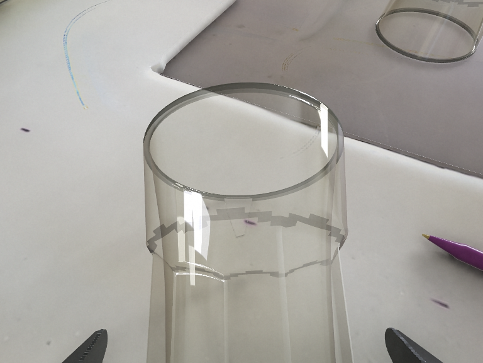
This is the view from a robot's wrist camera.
Input: How far are the tips of the gripper jaws from the purple pen seen at (470,256) in cm? Just the number.
Output: 12.3
Input: Where is the surface at (158,95) left-right relative to the gripper fingers, and how far in cm? Just the number. Use signs: + is right.
Output: -5.4
Input: camera view, up or down, to get the fingers pointed at the surface at (316,14)
Output: up
Input: So is the surface at (316,14) left of the fingers, or right of them?
Output: right
Input: How far ahead of your fingertips is the surface at (158,95), counting only the way the gripper faces in cm? Just the number.
Output: 15.7
Input: The surface at (316,14): how far in front of the fingers, along the direction the hand points in cm? Just the number.
Output: 27.1
